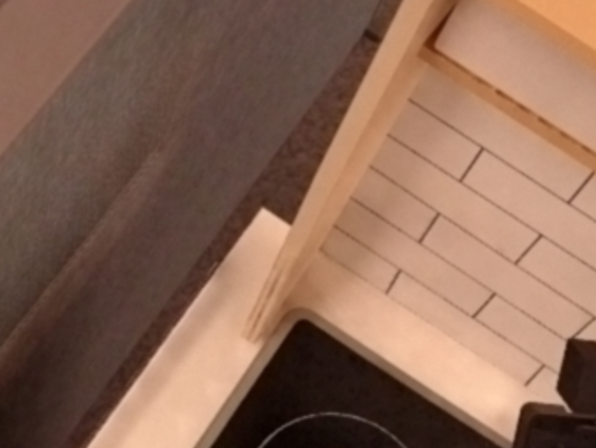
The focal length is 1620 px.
In the depth comparison of the spot at [117, 320] and the spot at [261, 380], the closer one is the spot at [261, 380].
In the depth comparison of the spot at [475, 150] and the spot at [29, 371], the closer one is the spot at [475, 150].
In the depth comparison of the spot at [203, 306] and the spot at [468, 127], the closer one is the spot at [468, 127].
The camera sees the spot at [164, 41] at a depth of 0.857 m.
